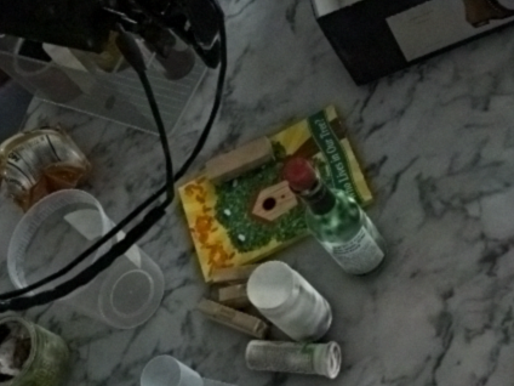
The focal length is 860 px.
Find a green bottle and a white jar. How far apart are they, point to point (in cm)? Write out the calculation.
Green bottle: pixel (366, 244), depth ~ 78.4 cm
White jar: pixel (309, 306), depth ~ 78.4 cm
Difference across the image ~ 7.7 cm
Depth difference = 78.4 - 78.4 = 0.0 cm
Total distance = sqrt(difference across the image**2 + depth difference**2) = sqrt(7.7**2 + 0.0**2) = 7.7 cm
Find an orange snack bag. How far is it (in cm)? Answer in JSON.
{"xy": [49, 160], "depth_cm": 101.6}
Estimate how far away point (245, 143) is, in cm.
95.8
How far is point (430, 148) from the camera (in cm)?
85.3
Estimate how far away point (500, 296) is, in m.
0.769
